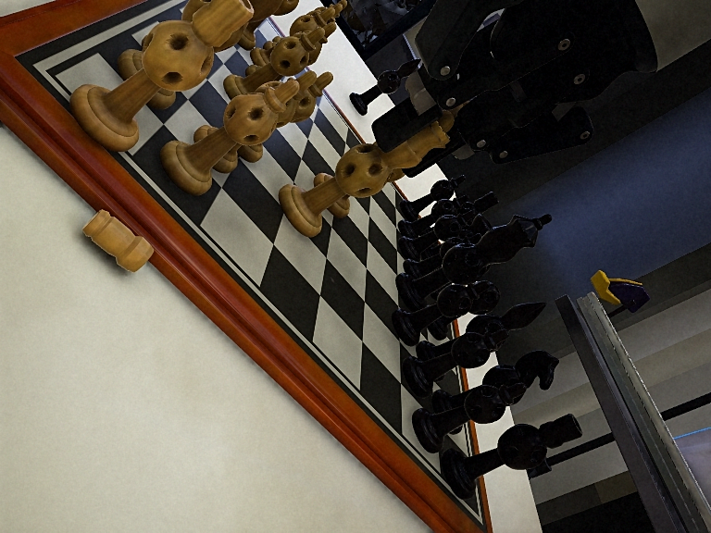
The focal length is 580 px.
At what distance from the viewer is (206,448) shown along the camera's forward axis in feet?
0.69

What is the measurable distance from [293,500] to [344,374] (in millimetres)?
77

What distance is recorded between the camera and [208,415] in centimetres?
21.9

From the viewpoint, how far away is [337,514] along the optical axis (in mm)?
255

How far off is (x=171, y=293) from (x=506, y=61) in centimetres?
18.6

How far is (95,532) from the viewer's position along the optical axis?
15.9 cm

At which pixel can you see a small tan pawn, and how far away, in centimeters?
(257, 116), 24.4 centimeters

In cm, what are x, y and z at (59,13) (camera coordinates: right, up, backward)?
(-12.6, 10.8, -24.8)

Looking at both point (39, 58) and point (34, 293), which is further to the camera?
point (39, 58)

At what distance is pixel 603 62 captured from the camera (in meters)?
0.29

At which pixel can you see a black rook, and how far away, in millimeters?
(530, 447), 323 millimeters

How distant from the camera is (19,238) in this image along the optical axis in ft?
0.61

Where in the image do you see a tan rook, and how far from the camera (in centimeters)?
[172, 43], 20.8 centimeters

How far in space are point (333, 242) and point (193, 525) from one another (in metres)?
0.22

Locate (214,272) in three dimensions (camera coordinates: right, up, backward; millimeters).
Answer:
(-60, -3, -247)

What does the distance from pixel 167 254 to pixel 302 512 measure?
118 mm

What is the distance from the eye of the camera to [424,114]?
299 millimetres

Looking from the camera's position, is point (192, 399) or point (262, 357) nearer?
point (192, 399)

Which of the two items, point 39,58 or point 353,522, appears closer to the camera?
point 39,58

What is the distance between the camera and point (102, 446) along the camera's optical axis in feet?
0.57
